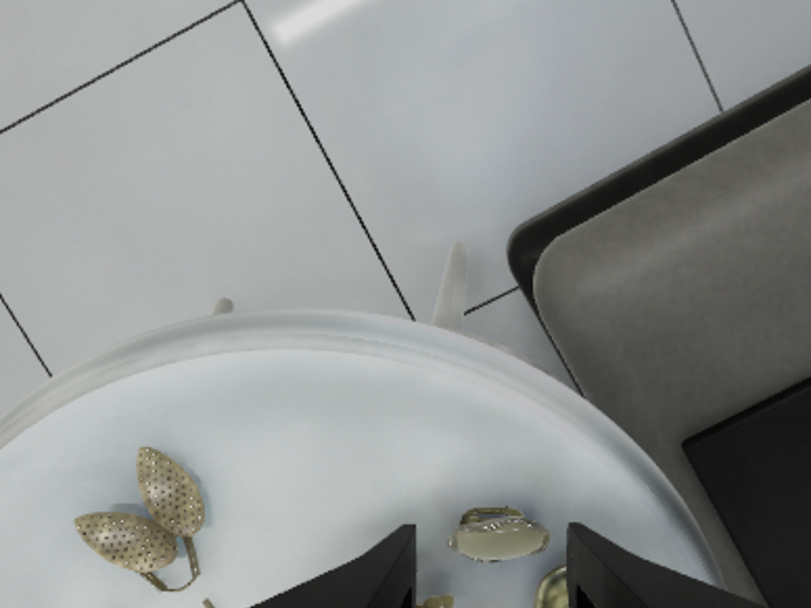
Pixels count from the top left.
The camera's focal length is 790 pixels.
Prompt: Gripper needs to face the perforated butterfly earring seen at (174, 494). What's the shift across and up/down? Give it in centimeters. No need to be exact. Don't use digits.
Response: seven centimetres to the left / one centimetre up

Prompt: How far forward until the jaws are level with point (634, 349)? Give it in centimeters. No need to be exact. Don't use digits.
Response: twenty-nine centimetres

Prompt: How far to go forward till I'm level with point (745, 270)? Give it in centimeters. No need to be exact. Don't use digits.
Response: twenty-nine centimetres

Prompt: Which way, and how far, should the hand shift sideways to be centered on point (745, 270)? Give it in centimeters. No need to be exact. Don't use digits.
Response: sixteen centimetres to the right

